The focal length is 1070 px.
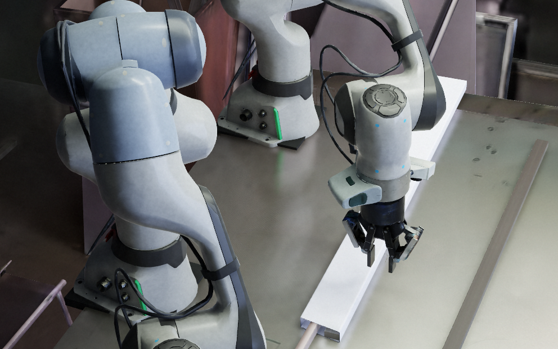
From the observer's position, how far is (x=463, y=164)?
7.204 ft

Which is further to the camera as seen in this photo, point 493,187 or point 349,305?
point 493,187

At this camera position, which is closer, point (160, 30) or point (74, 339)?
point (160, 30)

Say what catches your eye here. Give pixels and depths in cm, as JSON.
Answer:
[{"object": "stool", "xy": [18, 296], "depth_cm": 229.8}]

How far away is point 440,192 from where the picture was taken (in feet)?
6.965

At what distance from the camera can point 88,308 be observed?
74.25 inches

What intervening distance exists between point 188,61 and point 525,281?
0.837 m

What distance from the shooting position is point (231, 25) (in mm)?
3117

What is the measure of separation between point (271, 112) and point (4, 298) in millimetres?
701

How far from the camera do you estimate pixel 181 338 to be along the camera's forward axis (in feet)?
4.399

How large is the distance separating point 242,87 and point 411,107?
2.154 feet

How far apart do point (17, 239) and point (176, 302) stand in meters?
1.631

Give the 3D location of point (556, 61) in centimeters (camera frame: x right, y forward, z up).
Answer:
(82.8, 318.2, 33.8)

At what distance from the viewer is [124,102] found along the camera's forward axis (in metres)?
1.287

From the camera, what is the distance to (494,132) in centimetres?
228.6

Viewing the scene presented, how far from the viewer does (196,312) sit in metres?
1.382

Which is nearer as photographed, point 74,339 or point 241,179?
point 74,339

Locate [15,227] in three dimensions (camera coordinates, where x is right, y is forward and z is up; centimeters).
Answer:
(-84.1, 340.9, -17.0)
